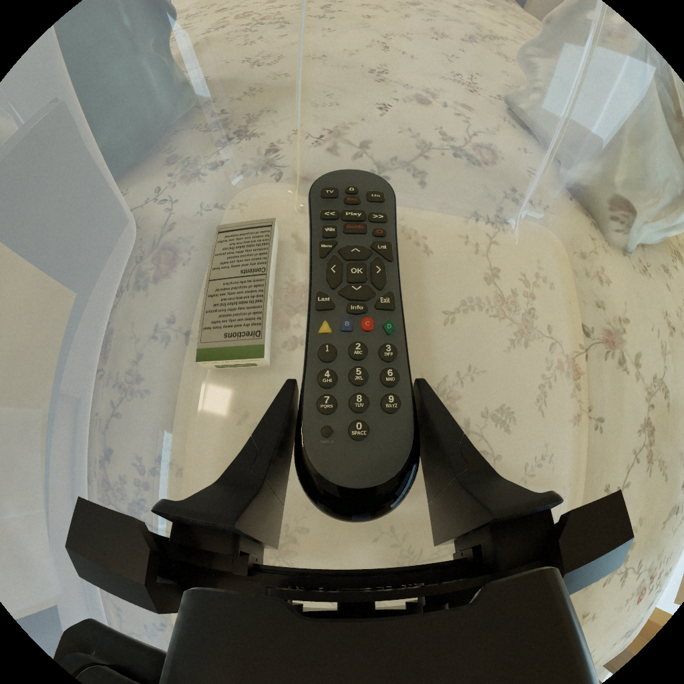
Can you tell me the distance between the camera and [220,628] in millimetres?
16

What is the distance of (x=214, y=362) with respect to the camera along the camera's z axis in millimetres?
170

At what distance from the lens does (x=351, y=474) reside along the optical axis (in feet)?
0.35

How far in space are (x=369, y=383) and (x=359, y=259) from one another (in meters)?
0.06

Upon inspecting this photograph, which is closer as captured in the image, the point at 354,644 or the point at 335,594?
the point at 354,644

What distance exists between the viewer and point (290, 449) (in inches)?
4.62

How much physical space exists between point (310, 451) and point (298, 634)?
0.09m

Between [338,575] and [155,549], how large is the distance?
0.06 meters

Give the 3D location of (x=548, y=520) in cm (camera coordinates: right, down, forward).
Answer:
(6.5, 5.6, 6.5)

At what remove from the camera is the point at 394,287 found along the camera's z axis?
0.445 ft

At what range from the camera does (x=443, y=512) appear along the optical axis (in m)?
0.10

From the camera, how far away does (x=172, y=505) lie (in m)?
0.06

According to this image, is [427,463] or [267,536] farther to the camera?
[427,463]

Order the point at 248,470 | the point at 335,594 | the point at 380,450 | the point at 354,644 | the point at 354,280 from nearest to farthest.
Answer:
the point at 354,644
the point at 335,594
the point at 248,470
the point at 380,450
the point at 354,280

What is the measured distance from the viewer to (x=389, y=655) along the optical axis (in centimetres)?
1.5

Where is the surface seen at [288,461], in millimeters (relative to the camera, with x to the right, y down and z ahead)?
(-22, 50, 116)

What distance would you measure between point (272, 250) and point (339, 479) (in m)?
0.15
